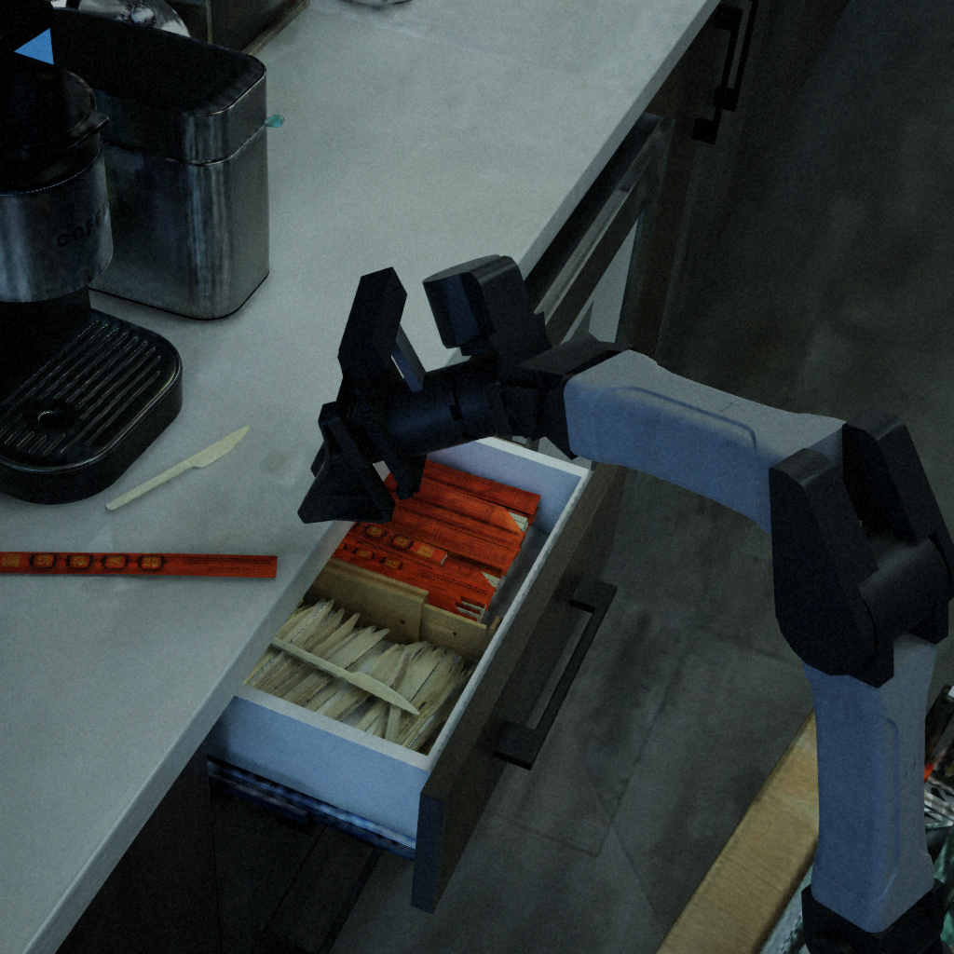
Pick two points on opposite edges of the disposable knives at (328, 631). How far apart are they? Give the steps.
Real size ≈ 3.2 cm
Opposite edges: (313, 616), (339, 642)
Apparent size = √((339 − 313)² + (642 − 616)²) = 37 px
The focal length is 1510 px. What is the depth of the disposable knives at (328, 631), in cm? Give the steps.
Distance from the camera = focal length × real size ÷ apparent size = 1510 × 3.2 ÷ 37 = 130.6 cm
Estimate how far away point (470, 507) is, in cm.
141.7
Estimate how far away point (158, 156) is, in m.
1.30
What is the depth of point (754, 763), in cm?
216.3
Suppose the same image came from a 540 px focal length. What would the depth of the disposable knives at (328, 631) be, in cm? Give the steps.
Distance from the camera = focal length × real size ÷ apparent size = 540 × 3.2 ÷ 37 = 46.7 cm
